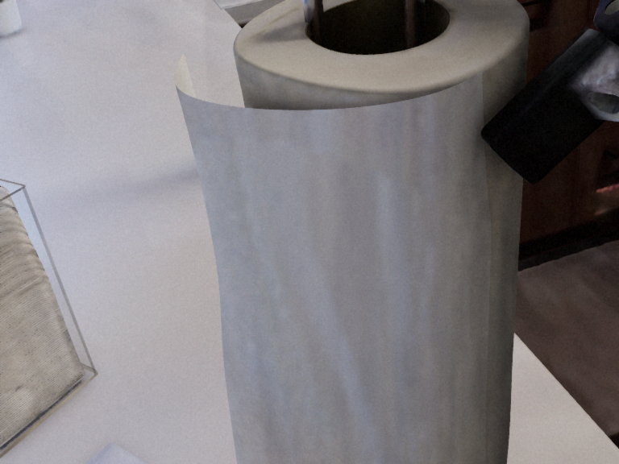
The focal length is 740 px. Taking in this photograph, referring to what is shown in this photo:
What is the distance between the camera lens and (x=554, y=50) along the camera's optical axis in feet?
5.404

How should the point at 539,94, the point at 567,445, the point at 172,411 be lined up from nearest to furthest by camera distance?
the point at 539,94 → the point at 567,445 → the point at 172,411

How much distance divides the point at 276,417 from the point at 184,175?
0.606 metres

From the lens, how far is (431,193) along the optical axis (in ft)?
0.646

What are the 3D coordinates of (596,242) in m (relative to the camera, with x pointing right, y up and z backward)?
(0.803, -0.030, -2.071)

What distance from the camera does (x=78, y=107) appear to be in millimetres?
1058

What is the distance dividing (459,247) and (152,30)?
121.4 centimetres

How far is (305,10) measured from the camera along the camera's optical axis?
0.723ft

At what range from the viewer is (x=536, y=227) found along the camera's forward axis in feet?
6.220

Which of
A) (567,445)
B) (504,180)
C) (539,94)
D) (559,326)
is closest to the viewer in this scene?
(539,94)

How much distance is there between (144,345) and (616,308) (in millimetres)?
1527

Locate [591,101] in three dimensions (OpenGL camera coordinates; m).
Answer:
(0.070, 0.032, -0.184)

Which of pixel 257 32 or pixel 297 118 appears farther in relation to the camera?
pixel 257 32

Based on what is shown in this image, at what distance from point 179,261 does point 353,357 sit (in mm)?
488

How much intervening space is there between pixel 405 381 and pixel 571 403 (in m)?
0.310

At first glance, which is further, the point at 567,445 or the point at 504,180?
the point at 567,445

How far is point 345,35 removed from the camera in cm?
23.7

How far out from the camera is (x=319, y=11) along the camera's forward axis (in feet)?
0.721

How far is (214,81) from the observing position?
1074mm

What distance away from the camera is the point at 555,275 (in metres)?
1.977

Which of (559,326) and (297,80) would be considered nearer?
(297,80)

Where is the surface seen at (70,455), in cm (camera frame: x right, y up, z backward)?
(-16.6, -15.6, -51.6)

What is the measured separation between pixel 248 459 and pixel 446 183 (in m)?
0.163
